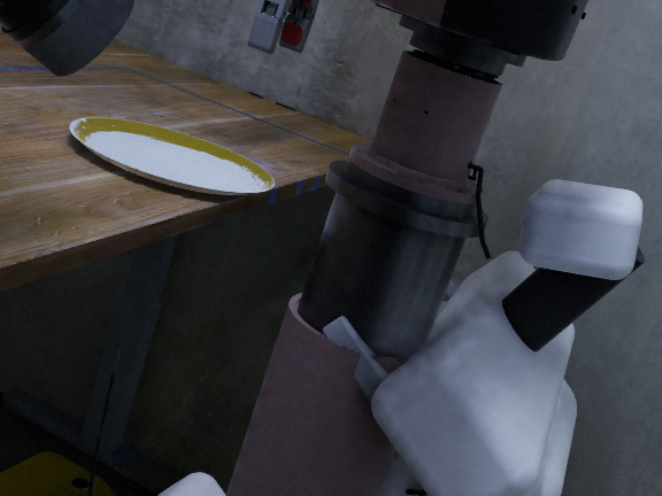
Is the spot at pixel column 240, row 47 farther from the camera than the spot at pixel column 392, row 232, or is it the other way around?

The spot at pixel column 240, row 47

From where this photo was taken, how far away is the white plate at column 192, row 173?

1.24 m

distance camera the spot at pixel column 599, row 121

1.76 m

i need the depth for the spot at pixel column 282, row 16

1.36 m

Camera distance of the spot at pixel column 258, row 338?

2.07 m

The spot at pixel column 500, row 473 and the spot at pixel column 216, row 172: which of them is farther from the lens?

The spot at pixel column 216, row 172

